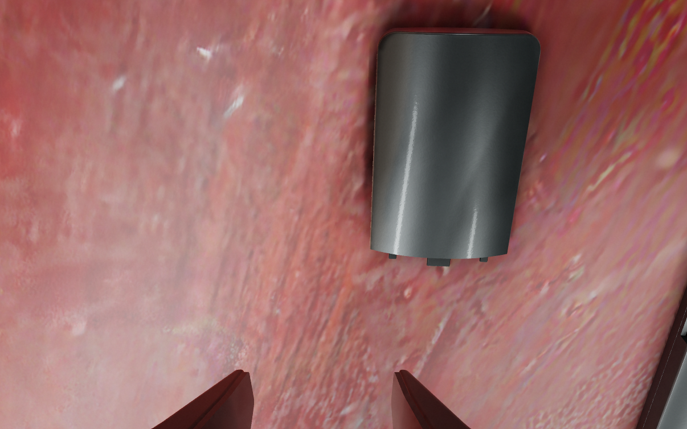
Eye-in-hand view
ok so the spot at pixel [266, 323] and the spot at pixel [541, 128], which one is further away from the camera in this shot
(A) the spot at pixel [541, 128] (B) the spot at pixel [266, 323]
(B) the spot at pixel [266, 323]
ok so the spot at pixel [661, 115] and the spot at pixel [272, 301], which one is further away from the camera in this shot
(A) the spot at pixel [272, 301] (B) the spot at pixel [661, 115]
(A) the spot at pixel [272, 301]
I need the actual distance from the spot at pixel [272, 301] to the black battery cover located at [432, 172], not the on-screen one.
(A) 0.037 metres (B) 0.021 metres (C) 0.063 metres
(C) 0.063 metres
The black battery cover located at [432, 172] is how far from the camera?
(A) 0.236 metres (B) 0.133 metres (C) 0.419 metres (D) 0.075 metres
(B) 0.133 metres
Depth reading at the spot at pixel [642, 147]?
(A) 0.043 metres (B) 0.136 metres (C) 0.076 metres
(B) 0.136 metres
What's the 3D distance the spot at pixel [642, 147] to the spot at pixel [320, 235]?
(A) 0.084 metres (B) 0.654 metres (C) 0.166 metres (D) 0.330 metres
(A) 0.084 metres
